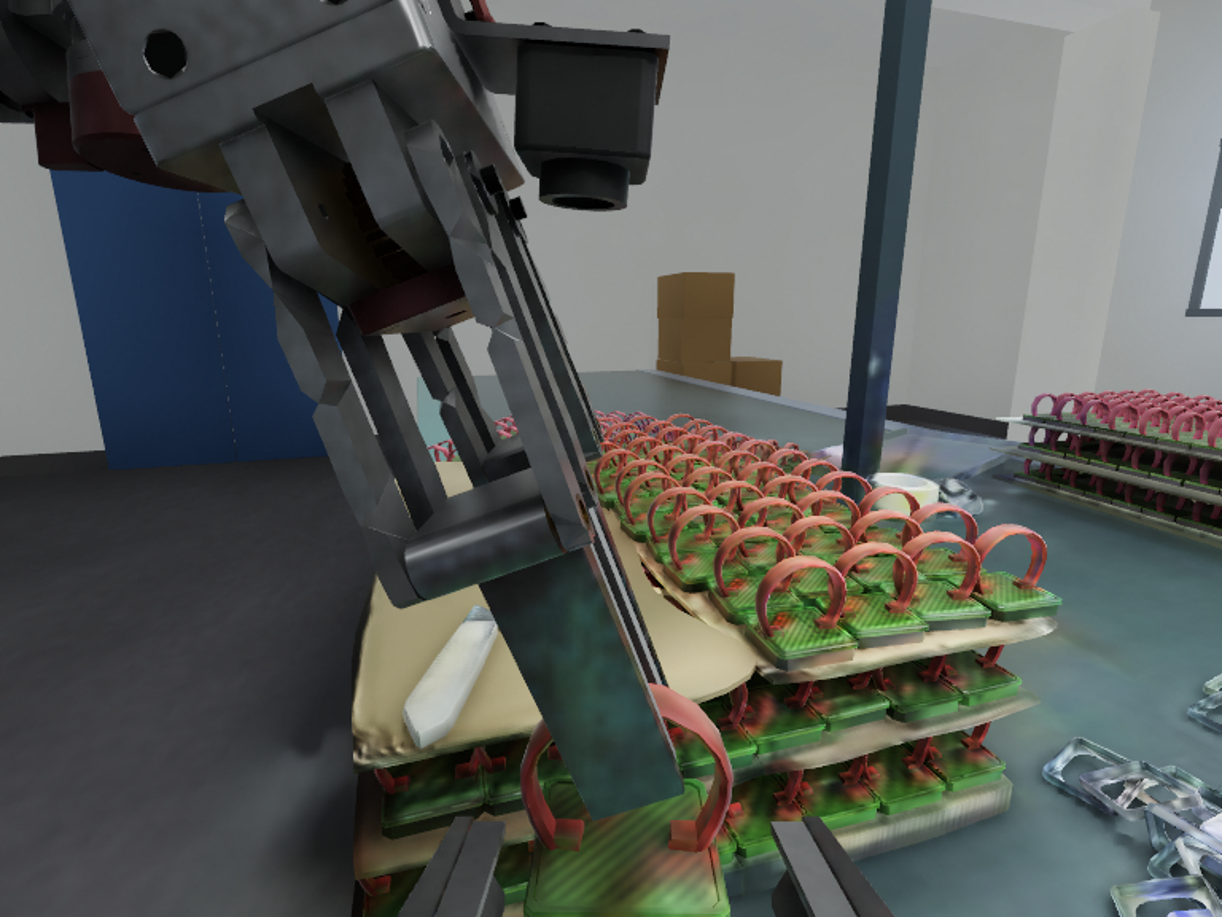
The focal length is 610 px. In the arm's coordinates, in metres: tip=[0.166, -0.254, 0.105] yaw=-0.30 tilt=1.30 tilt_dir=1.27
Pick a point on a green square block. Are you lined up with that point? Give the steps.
Green square block: at (772, 632)
Spot straight below the gripper: (636, 864)
Offset right in the image ≈ 0.076 m
Offset up in the image ≈ 0.160 m
Image right, in the arm's axes = (cos(yaw), sin(yaw)) = (cos(-0.30), sin(-0.30)) = (0.955, -0.296)
Image up, in the arm's axes = (-sin(yaw), cos(yaw)) = (0.296, 0.955)
Move = offset right * image right + offset up * image up = 0.076 * (0.955, -0.296) + 0.160 * (0.296, 0.955) = (0.120, 0.130) m
Goal = tip + move = (0.166, -0.254) + (0.120, 0.130) = (0.286, -0.124) m
Length of the move = sqrt(0.120^2 + 0.130^2) = 0.177 m
Lined up (within 0.02 m)? 0.177 >= 0.02, so no
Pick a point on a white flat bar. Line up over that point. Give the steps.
White flat bar: at (462, 661)
Spot straight below the gripper: (636, 864)
Offset right in the image ≈ -0.078 m
Offset up in the image ≈ 0.141 m
Image right, in the arm's axes = (cos(yaw), sin(yaw)) = (cos(-0.30), sin(-0.30)) = (0.955, -0.296)
Image up, in the arm's axes = (-sin(yaw), cos(yaw)) = (0.296, 0.955)
Move = offset right * image right + offset up * image up = -0.078 * (0.955, -0.296) + 0.141 * (0.296, 0.955) = (-0.033, 0.158) m
Goal = tip + move = (0.166, -0.254) + (-0.033, 0.158) = (0.133, -0.096) m
Length of the move = sqrt((-0.033)^2 + 0.158^2) = 0.161 m
Already lined up (within 0.02 m)? 0.161 >= 0.02, so no
